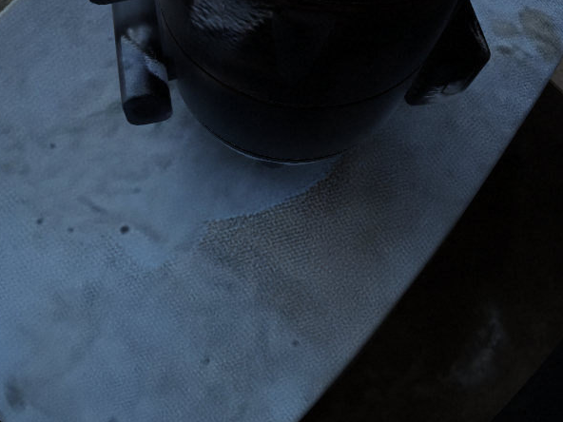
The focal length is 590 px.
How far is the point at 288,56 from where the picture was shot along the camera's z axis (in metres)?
0.175

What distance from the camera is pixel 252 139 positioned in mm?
239

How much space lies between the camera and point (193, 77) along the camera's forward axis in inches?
8.61

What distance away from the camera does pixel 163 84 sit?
0.722 feet

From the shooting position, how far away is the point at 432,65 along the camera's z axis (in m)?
0.218

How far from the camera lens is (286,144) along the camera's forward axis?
0.780 ft
